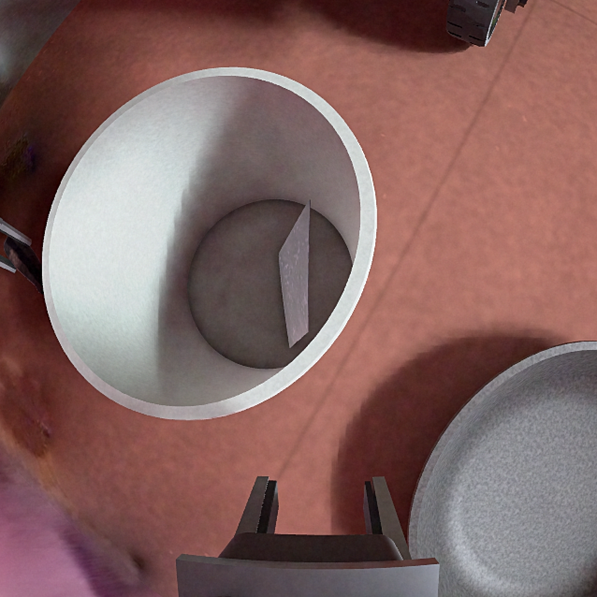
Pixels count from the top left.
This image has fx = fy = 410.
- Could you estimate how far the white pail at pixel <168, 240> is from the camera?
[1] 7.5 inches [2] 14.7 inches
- 2
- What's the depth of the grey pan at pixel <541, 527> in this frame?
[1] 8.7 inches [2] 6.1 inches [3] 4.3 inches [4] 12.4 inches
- 4
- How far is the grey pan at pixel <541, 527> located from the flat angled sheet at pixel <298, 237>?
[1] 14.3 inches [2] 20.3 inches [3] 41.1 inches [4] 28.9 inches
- 1
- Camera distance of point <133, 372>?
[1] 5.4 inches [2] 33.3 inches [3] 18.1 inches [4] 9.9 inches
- 4
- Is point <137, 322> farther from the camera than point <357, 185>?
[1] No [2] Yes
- 2
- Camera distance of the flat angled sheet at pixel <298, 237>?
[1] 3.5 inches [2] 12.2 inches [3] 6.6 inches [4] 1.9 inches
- 2
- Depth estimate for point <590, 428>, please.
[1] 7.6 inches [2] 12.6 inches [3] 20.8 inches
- 2
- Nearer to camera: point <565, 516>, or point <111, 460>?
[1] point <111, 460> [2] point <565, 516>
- 2
